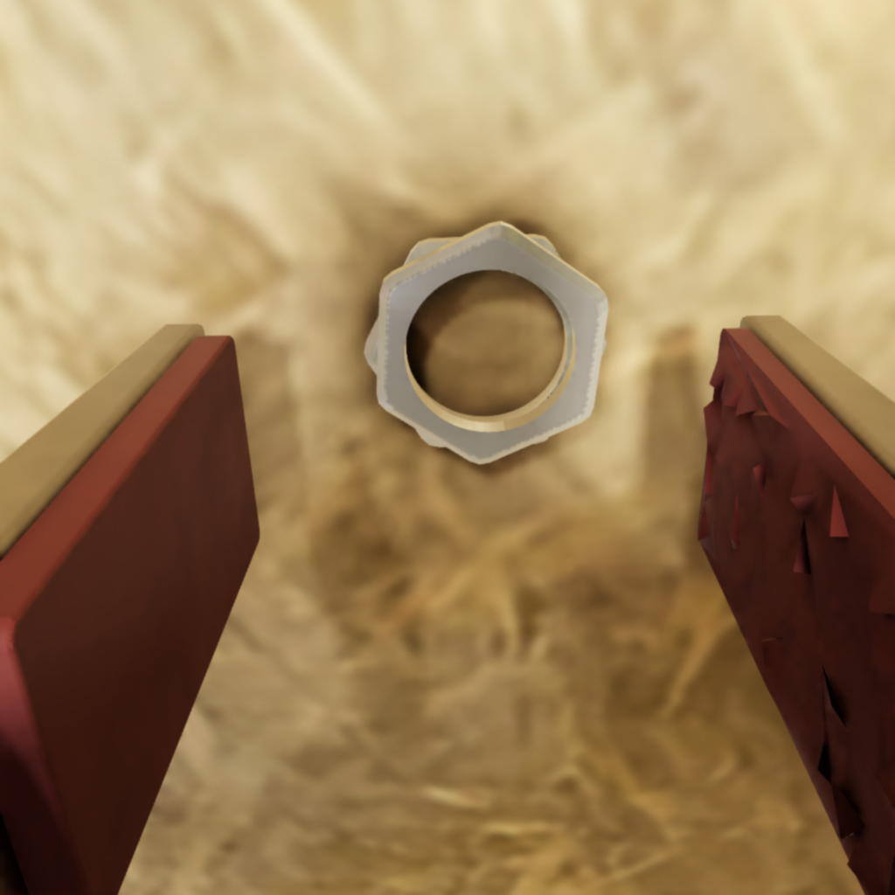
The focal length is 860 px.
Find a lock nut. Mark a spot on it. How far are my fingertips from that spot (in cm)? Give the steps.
Where the fingertips would meet: pixel (471, 438), depth ≈ 8.1 cm
Lock nut: pixel (565, 412), depth ≈ 10.1 cm
Forward = object depth - fingertip depth = 10.1 - 8.1 = 2.0 cm
Right of the fingertips ≈ 1.2 cm
Down from the fingertips ≈ -0.3 cm
Straight-line distance = sqrt(forward^2 + right^2 + down^2) = sqrt(2.0^2 + 1.2^2 + (-0.3)^2) = 2.4 cm
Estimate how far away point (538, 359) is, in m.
0.11
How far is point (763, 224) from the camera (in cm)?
10.0
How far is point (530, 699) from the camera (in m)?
0.13
